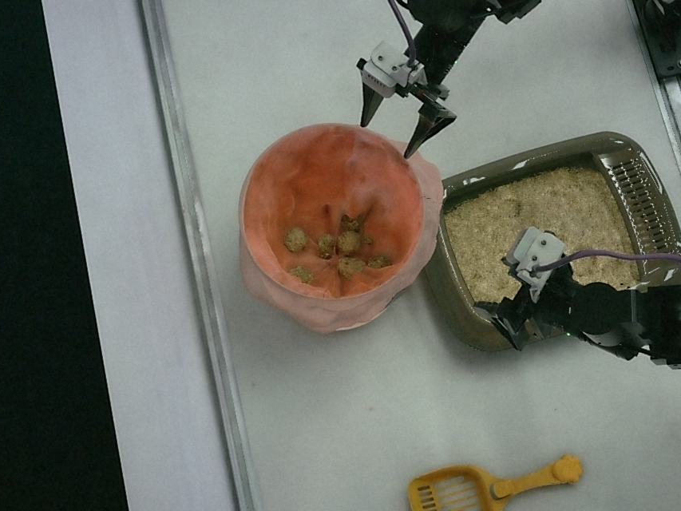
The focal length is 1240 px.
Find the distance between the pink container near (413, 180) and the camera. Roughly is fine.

It's roughly 1.6 m from the lens.

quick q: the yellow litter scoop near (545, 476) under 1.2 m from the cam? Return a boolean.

false

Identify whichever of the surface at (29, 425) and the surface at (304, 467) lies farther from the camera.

It's the surface at (29, 425).

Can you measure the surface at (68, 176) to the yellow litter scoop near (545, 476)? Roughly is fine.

About 1.4 m, straight-line.

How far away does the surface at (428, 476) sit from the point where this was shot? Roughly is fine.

The depth is 1.7 m.

